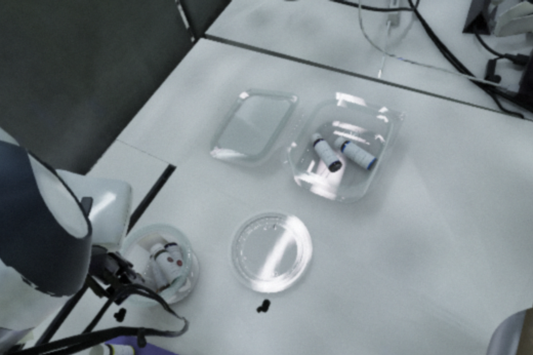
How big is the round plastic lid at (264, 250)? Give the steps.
Physical size ≈ 13.2 cm
Edges: (227, 250), (311, 250)
Size in the image = 311 - 227 = 84 px
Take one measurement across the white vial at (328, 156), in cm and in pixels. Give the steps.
Physical size ≈ 6.7 cm
Edges: (316, 139), (338, 170)
Size in the image = sqrt((338 - 316)^2 + (170 - 139)^2) = 38 px
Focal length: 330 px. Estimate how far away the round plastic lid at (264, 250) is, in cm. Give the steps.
Distance from the camera = focal length * physical size / size in the image = 330 * 13.2 / 84 = 51.9 cm
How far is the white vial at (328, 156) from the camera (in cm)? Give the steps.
Distance from the camera = focal length * physical size / size in the image = 330 * 6.7 / 38 = 58.2 cm
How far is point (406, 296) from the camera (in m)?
0.460
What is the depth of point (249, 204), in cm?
57.2
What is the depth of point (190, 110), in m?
0.705
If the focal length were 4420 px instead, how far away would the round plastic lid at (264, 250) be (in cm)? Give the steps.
Distance from the camera = focal length * physical size / size in the image = 4420 * 13.2 / 84 = 694.6 cm
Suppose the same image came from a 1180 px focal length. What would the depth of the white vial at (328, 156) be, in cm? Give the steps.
Distance from the camera = focal length * physical size / size in the image = 1180 * 6.7 / 38 = 208.1 cm
